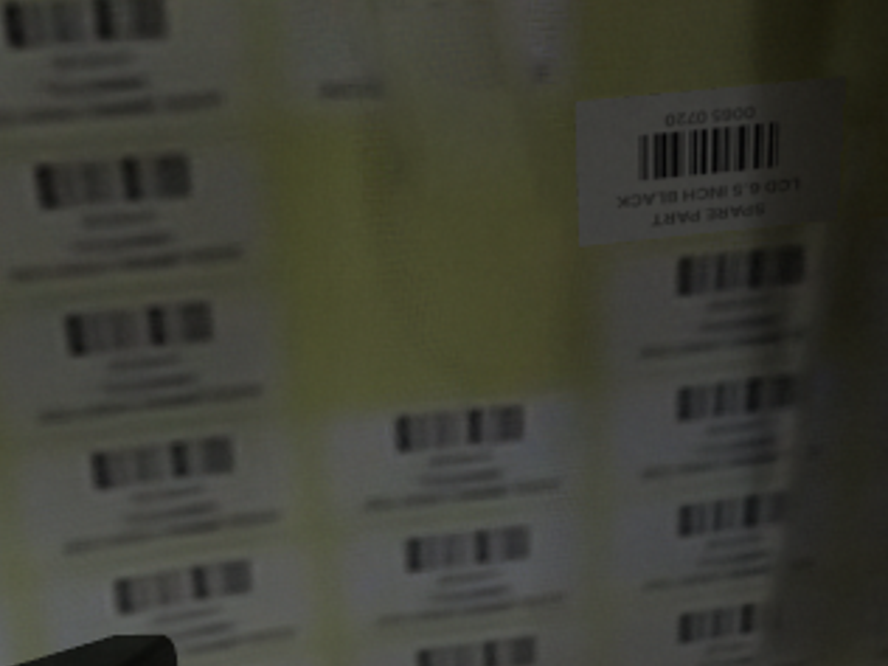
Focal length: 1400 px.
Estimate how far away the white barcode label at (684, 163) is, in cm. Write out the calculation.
True span: about 3.9 cm
Edges: (576, 174), (842, 148)
Apparent span = sqrt((842 - 576)^2 + (174 - 148)^2) = 267 px
Distance = focal length * true span / apparent span = 1400 * 3.9 / 267 = 20.4 cm
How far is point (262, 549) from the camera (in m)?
0.212
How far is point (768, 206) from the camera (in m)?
0.202
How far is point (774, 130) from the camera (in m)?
0.197
